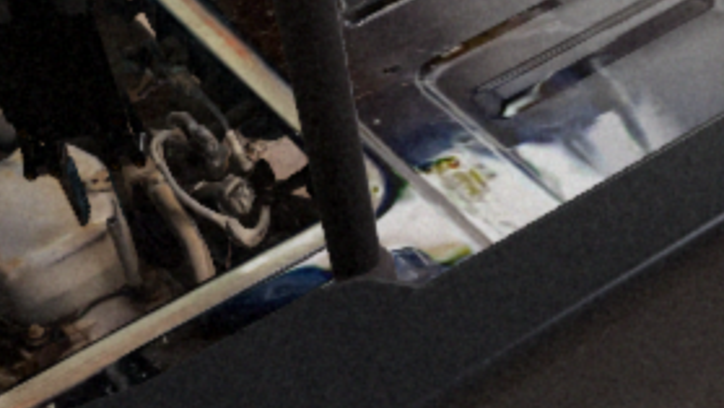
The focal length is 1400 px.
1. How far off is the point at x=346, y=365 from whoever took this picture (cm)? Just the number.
60.7
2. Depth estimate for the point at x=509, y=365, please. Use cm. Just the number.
60.5
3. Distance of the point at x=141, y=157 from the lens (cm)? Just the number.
112.8
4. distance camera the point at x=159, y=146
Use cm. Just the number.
125.0
